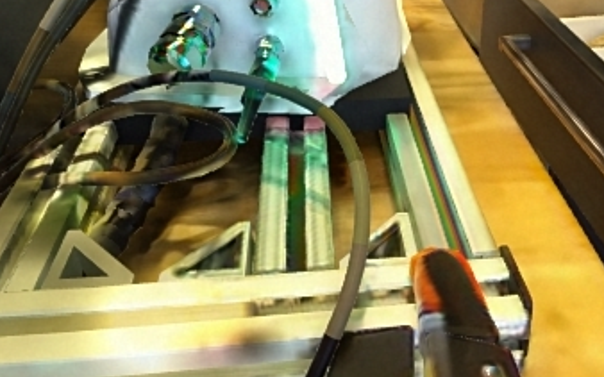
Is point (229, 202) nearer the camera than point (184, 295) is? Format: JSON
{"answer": false}
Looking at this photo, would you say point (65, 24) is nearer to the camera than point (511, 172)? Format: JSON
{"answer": true}
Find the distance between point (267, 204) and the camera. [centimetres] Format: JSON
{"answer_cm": 31.7}
